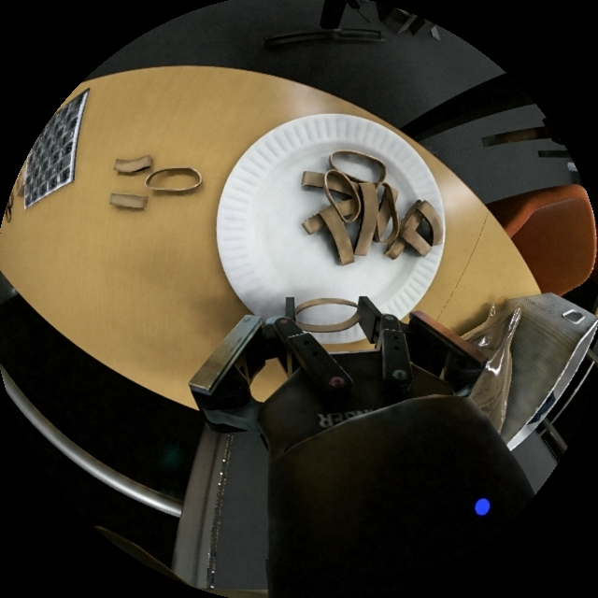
At what distance from the camera does the rubber band near (311,329) appear?
A. 29.7 inches B. 3.1 inches C. 13.9 inches D. 6.5 inches
D
Compute the depth of the surface at (99,238) in camera coordinates.
A. 4.8 inches B. 6.8 inches C. 3.4 inches
B
Which is at less depth: the surface at (500,249) or the surface at (340,105)?
A. the surface at (500,249) B. the surface at (340,105)
B
The surface at (247,513): less than 20 inches from camera?
A. Yes B. No
A
Please determine whether the surface at (78,334) is closer to the camera than the surface at (205,259).
A. Yes B. No
B
Report the depth value at the surface at (391,269).
A. 8.2 inches B. 4.6 inches
A
